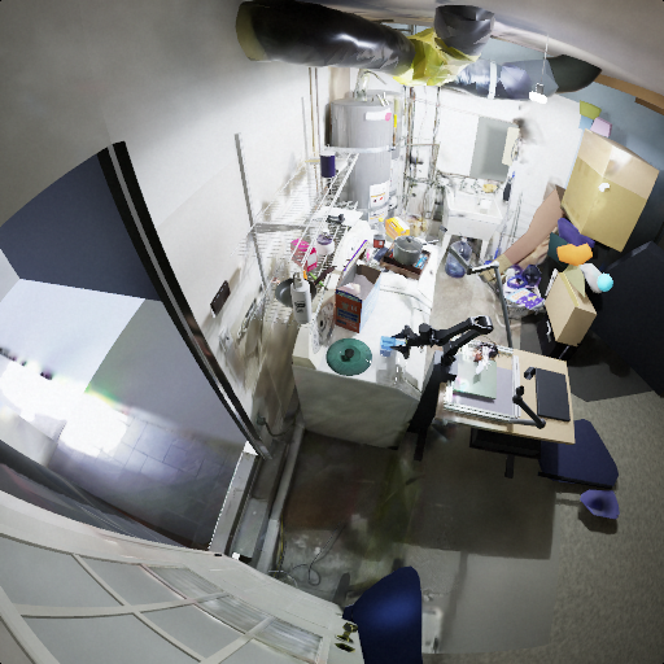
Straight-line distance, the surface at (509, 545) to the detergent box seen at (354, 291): 2.1 meters.
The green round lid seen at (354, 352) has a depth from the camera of 1.7 meters.
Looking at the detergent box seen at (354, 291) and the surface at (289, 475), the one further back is the surface at (289, 475).
